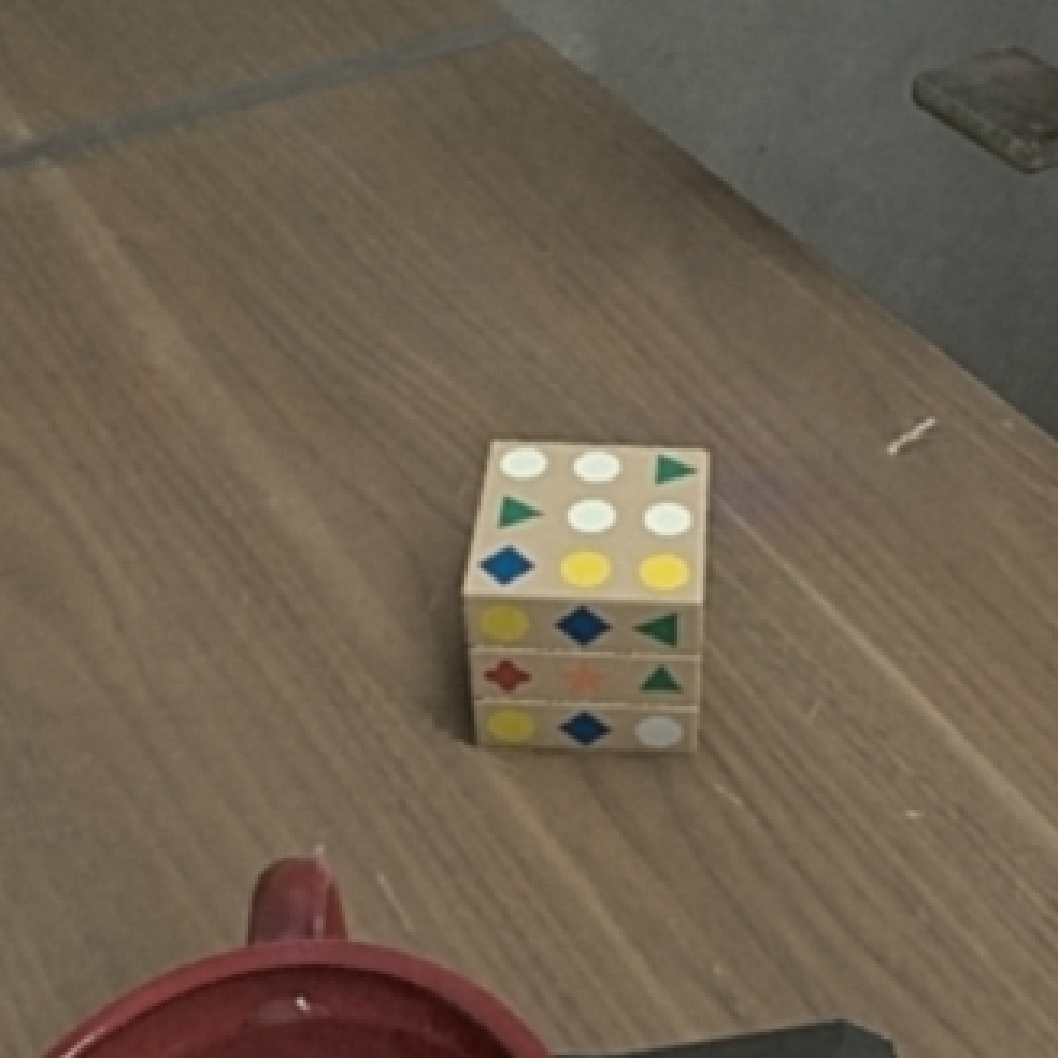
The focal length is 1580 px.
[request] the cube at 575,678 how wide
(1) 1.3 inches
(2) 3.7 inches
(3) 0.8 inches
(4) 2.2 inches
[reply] (4) 2.2 inches
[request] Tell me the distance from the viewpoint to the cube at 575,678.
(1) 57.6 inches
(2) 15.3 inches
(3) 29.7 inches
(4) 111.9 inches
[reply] (2) 15.3 inches
